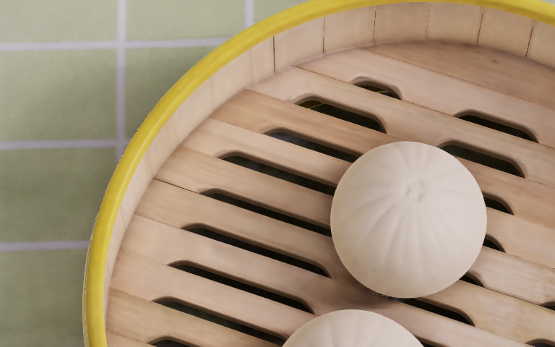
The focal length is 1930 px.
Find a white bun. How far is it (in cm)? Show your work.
Pixel: (399, 242)
Endpoints: (330, 219), (486, 219)
Apparent size = 486 − 330 = 156 px
Physical size ≈ 5.1 cm
Distance = focal length × physical size ÷ apparent size = 1930 × 5.1 ÷ 156 = 63.1 cm
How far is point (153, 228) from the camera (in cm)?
65.1
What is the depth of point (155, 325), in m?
0.638
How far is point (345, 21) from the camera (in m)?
0.656
